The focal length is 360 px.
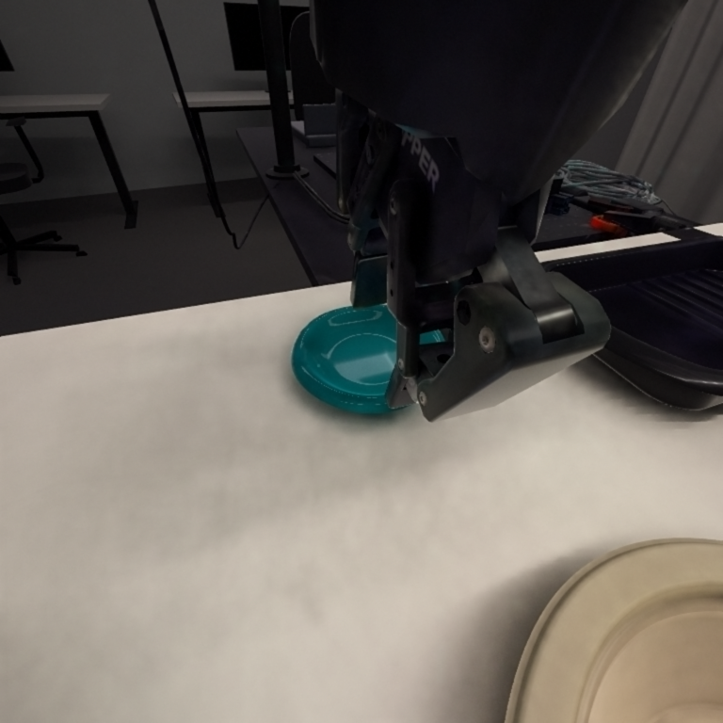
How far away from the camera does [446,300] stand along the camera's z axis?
12.0cm

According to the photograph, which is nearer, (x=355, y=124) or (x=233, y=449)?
(x=355, y=124)

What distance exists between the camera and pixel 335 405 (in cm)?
19.2

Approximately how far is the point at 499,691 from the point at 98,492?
17.2cm

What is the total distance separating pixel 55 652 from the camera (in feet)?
0.389

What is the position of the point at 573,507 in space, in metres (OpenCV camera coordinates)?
(0.092, 0.064, 0.158)

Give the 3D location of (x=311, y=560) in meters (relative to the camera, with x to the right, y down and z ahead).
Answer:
(-0.019, 0.077, 0.141)

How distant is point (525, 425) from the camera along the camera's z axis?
7.62 inches

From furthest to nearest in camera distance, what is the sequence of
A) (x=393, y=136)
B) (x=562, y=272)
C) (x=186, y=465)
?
(x=562, y=272)
(x=186, y=465)
(x=393, y=136)

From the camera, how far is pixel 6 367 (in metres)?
0.226

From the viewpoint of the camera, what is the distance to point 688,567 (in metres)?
0.106

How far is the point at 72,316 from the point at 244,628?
2014 mm

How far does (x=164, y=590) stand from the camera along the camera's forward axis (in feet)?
0.435

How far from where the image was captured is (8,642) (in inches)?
4.75

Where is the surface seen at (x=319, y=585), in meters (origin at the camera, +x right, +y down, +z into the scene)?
(-0.015, 0.082, 0.134)

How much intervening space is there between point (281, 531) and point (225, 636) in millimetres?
38

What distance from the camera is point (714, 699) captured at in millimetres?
109

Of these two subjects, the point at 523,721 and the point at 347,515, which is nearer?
the point at 523,721

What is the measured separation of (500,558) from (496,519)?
0.016m

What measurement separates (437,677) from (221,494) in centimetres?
10.6

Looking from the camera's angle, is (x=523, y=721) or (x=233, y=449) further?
(x=233, y=449)

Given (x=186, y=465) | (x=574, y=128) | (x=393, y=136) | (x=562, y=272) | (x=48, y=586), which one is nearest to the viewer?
(x=574, y=128)

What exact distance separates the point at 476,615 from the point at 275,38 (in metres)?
0.812
